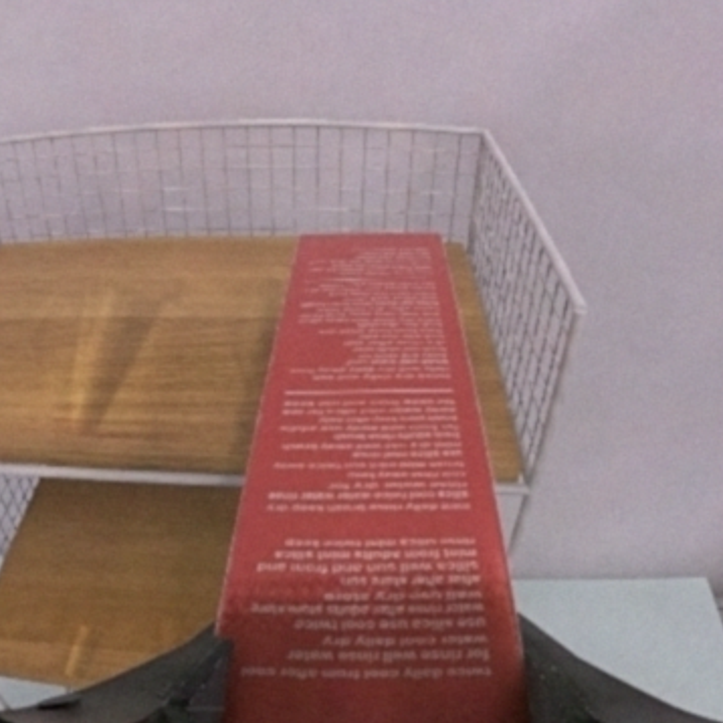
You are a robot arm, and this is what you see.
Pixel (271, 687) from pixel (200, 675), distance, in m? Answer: 0.016 m
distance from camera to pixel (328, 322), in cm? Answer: 19.5 cm
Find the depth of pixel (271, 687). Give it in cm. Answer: 9.9 cm
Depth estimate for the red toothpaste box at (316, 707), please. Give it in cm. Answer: 9.6 cm
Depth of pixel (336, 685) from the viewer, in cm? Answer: 9.9 cm
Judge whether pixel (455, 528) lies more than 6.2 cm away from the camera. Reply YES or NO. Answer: YES
